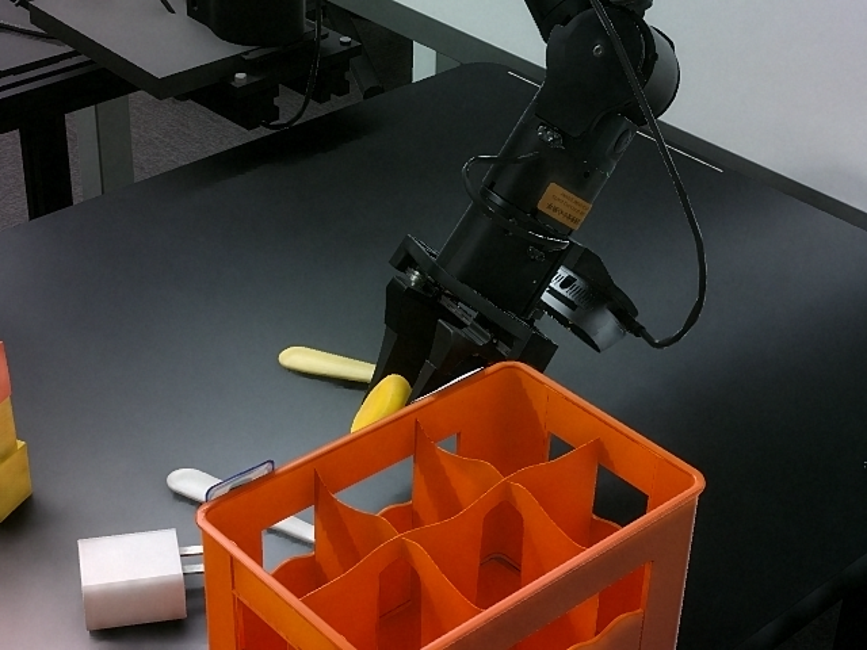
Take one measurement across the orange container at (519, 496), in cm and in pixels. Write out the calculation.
Actual span ≈ 21.8 cm
Edges: (202, 505), (695, 505)
Span in the image = 695 - 202 = 493 px
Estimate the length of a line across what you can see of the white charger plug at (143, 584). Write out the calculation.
Actual span ≈ 4.7 cm
Edges: (137, 533), (148, 622)
Span in the image = √((148 - 137)² + (622 - 533)²) = 90 px
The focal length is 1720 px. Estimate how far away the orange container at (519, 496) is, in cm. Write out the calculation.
Depth = focal length × actual span / span in the image = 1720 × 21.8 / 493 = 76.1 cm
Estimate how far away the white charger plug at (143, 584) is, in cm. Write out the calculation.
Depth = focal length × actual span / span in the image = 1720 × 4.7 / 90 = 89.8 cm
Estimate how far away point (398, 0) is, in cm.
154.5
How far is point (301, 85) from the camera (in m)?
1.36
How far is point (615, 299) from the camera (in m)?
0.96
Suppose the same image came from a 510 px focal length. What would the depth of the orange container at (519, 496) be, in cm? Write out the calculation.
Depth = focal length × actual span / span in the image = 510 × 21.8 / 493 = 22.6 cm
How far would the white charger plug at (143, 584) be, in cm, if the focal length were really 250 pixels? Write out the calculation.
Depth = focal length × actual span / span in the image = 250 × 4.7 / 90 = 13.1 cm
